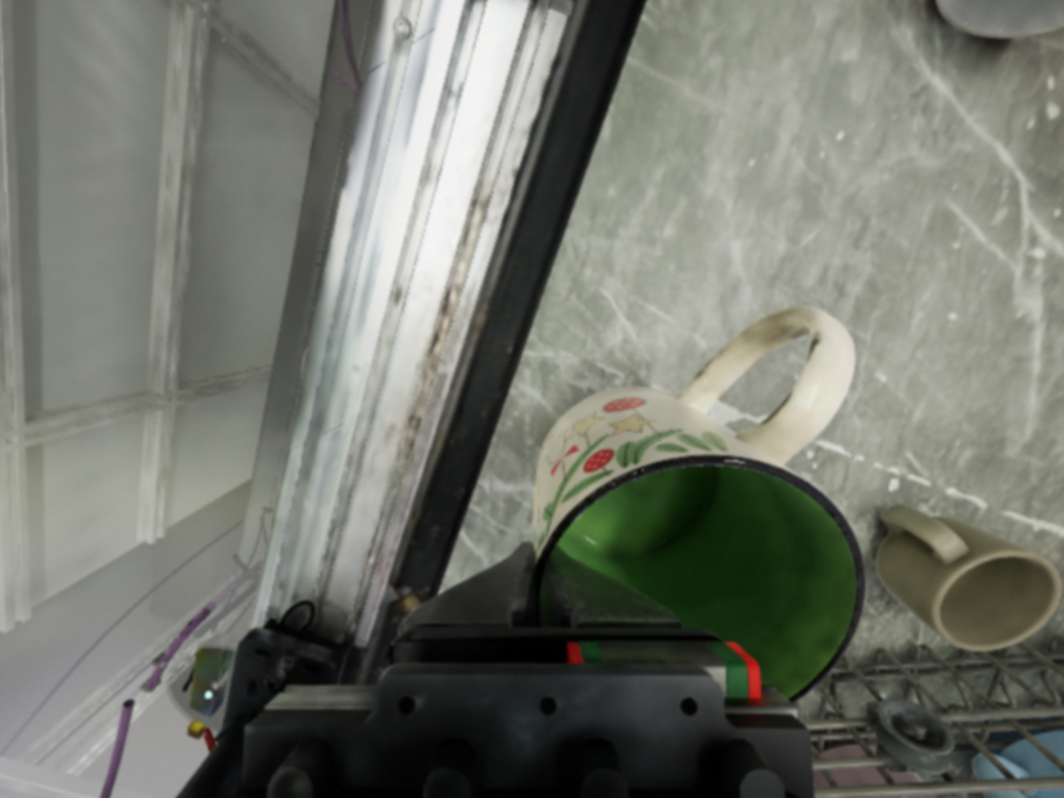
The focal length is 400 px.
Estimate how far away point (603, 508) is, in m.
0.227
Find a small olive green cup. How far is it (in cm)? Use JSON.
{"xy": [1008, 606], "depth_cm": 23.5}
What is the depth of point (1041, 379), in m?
0.236
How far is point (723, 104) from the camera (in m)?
0.203
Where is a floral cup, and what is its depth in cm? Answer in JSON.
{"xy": [707, 544], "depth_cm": 20.9}
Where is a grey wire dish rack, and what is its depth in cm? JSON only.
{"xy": [919, 742], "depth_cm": 20.8}
